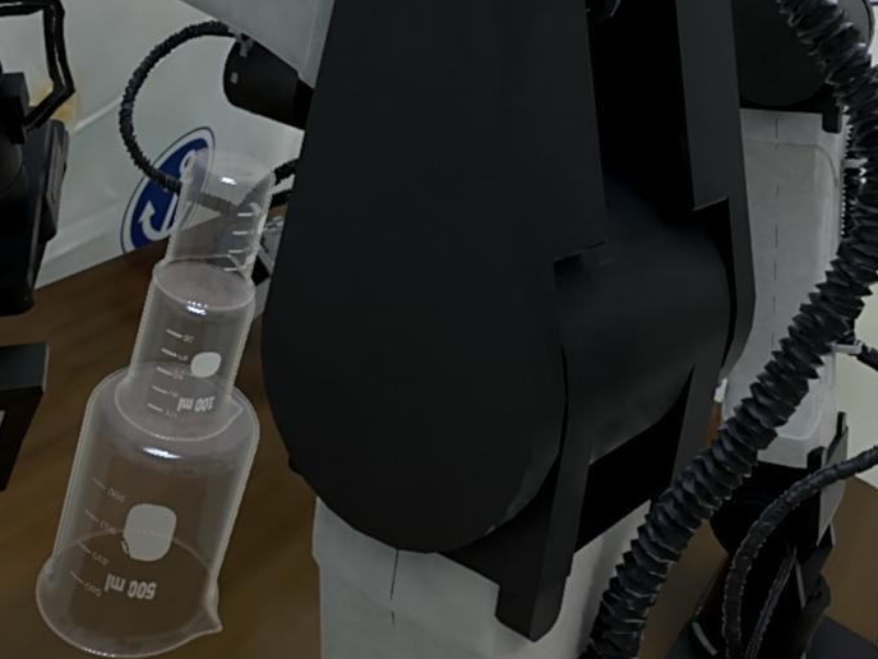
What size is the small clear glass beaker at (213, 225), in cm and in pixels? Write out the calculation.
Physical size ≈ 7.6 cm
Edges: (199, 307), (228, 148)
Apparent size = sqrt((228 - 199)^2 + (307 - 148)^2) = 162 px
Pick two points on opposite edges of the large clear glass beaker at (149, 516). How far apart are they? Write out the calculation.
Physical size ≈ 8.4 cm
Edges: (65, 500), (230, 533)
Apparent size = sqrt((230 - 65)^2 + (533 - 500)^2) = 168 px
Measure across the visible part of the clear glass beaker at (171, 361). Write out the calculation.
Physical size ≈ 5.1 cm
Edges: (132, 354), (236, 373)
Apparent size = sqrt((236 - 132)^2 + (373 - 354)^2) = 106 px
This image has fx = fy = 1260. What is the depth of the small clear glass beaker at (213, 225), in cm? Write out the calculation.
Distance from the camera = focal length * physical size / apparent size = 1260 * 7.6 / 162 = 59.1 cm
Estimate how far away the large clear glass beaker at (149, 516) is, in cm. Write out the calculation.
Distance from the camera = focal length * physical size / apparent size = 1260 * 8.4 / 168 = 63.0 cm
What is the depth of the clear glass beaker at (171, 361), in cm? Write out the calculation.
Distance from the camera = focal length * physical size / apparent size = 1260 * 5.1 / 106 = 60.6 cm
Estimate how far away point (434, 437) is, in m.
0.22
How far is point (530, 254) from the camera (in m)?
0.21
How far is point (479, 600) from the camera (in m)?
0.23
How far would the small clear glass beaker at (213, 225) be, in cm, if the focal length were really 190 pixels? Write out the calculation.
Distance from the camera = focal length * physical size / apparent size = 190 * 7.6 / 162 = 8.9 cm
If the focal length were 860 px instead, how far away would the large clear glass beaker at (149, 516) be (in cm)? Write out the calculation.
Distance from the camera = focal length * physical size / apparent size = 860 * 8.4 / 168 = 43.0 cm
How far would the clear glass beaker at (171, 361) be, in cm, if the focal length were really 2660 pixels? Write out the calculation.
Distance from the camera = focal length * physical size / apparent size = 2660 * 5.1 / 106 = 128.0 cm
